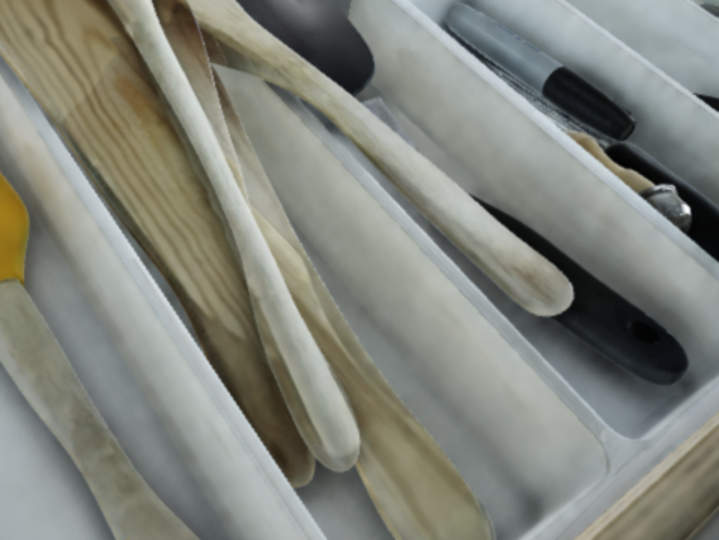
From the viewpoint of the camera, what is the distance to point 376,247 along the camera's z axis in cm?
24.9

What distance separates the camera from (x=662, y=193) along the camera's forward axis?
290mm

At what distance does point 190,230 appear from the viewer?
0.733 feet

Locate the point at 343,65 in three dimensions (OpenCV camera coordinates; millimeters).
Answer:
(-7, -96, 314)

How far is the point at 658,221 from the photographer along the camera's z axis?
26.2 centimetres

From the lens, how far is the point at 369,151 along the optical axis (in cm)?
25.7

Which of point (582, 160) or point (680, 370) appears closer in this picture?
point (680, 370)

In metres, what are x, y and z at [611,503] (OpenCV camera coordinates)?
(0.070, 0.065, 0.179)

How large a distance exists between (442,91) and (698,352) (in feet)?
0.554

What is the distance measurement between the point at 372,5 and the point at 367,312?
0.178 m

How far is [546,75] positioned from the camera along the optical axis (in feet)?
1.203

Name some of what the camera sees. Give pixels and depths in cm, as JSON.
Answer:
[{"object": "wooden utensil", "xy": [442, 196], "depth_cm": 25.3}, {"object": "grey marker", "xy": [479, 29], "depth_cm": 39.5}]

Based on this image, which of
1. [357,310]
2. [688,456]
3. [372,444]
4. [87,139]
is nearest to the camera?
[688,456]

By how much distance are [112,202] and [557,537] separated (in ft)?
0.569

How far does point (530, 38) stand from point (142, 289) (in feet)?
0.954

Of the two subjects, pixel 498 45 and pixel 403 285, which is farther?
pixel 498 45

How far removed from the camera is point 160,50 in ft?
0.801

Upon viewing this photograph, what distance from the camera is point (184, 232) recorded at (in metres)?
0.223
